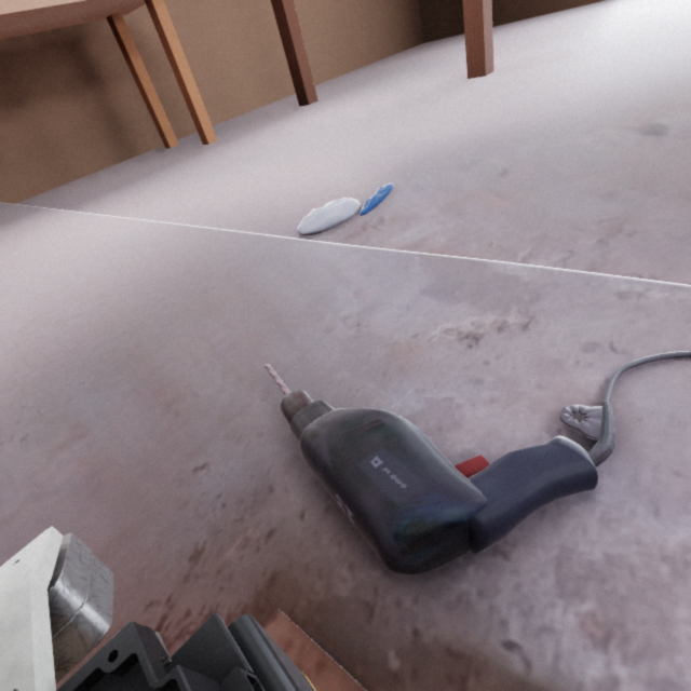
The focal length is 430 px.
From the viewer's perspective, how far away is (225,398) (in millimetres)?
525

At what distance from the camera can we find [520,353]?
1.530 ft

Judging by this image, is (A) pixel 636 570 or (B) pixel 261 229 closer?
(A) pixel 636 570

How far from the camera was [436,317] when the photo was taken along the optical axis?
1.823 ft

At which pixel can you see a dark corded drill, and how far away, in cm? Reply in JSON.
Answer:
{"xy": [361, 466], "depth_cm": 32.1}

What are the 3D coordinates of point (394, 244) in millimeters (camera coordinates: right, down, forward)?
(98, -202, 864)

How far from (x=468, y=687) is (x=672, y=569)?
0.489 ft

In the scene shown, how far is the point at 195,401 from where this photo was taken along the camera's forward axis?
53.6cm

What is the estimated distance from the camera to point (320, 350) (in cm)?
55.9

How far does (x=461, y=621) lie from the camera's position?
0.280 metres

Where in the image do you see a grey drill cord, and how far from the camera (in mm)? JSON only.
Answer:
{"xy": [605, 424], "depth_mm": 350}

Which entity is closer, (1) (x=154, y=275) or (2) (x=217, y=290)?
(2) (x=217, y=290)

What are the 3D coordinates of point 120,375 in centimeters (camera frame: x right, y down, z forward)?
(-32.8, 4.3, 63.0)

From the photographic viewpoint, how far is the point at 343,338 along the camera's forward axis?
568 millimetres

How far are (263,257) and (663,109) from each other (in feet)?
3.649

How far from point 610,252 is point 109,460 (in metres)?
0.735

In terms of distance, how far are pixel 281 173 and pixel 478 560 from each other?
1.533 meters

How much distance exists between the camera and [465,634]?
273 millimetres

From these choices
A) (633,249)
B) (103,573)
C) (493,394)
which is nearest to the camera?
(103,573)
